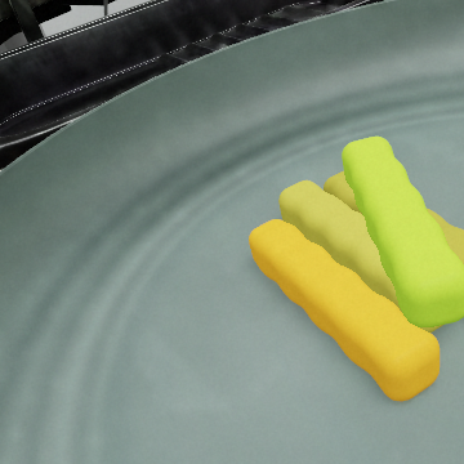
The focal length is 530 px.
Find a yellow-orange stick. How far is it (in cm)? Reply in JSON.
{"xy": [362, 315], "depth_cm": 9.5}
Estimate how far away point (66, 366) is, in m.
0.116
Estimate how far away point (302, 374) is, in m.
0.102
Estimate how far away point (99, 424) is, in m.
0.103
